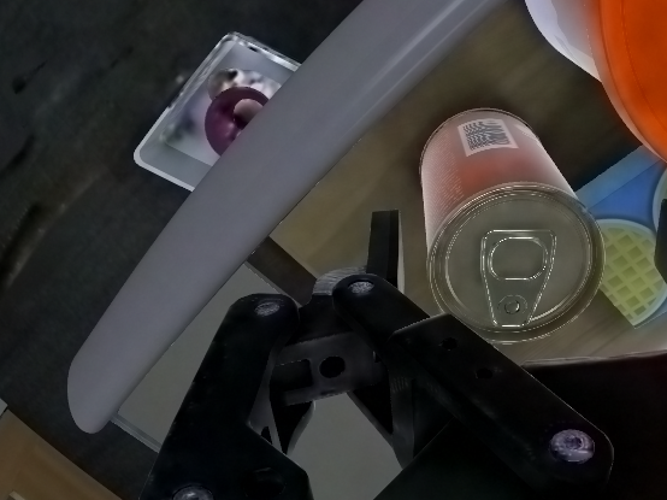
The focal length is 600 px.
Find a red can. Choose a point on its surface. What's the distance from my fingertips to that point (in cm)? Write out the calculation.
Where the fingertips would meet: at (528, 223), depth: about 17.1 cm
Red can: at (517, 262), depth: about 17.6 cm
Ahead = object depth - fingertip depth = 17.6 - 17.1 = 0.5 cm
Right of the fingertips: about -0.2 cm
Down from the fingertips: about 1.1 cm
Total distance = sqrt(ahead^2 + right^2 + down^2) = sqrt(0.5^2 + (-0.2)^2 + 1.1^2) = 1.2 cm
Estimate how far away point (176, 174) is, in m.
1.192
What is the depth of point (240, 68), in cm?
119.2
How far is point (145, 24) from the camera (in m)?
1.188
